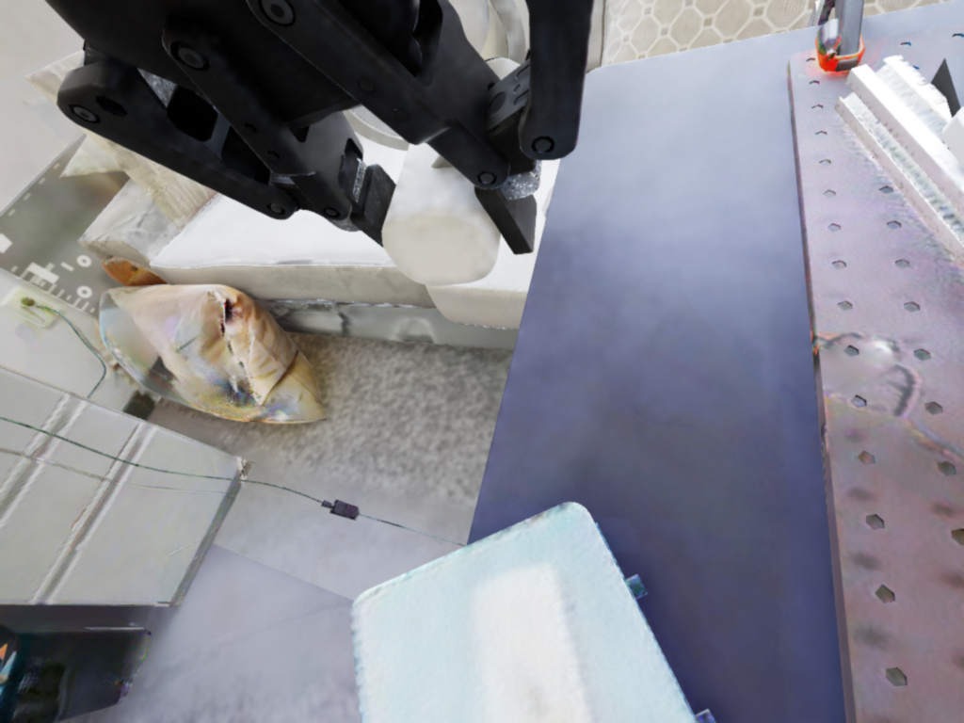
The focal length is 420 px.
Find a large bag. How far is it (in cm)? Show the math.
Position in the image: (248, 371)
Edges: (111, 353), (302, 353)
Apparent span = 302 - 111 = 191 px
True span ≈ 51.3 cm
Distance = focal length · true span / apparent span = 420 · 51.3 / 191 = 112.8 cm
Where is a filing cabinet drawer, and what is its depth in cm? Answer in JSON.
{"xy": [110, 562], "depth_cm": 94.8}
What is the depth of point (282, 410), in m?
1.165
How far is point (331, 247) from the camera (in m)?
0.924
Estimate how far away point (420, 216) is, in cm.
12.8
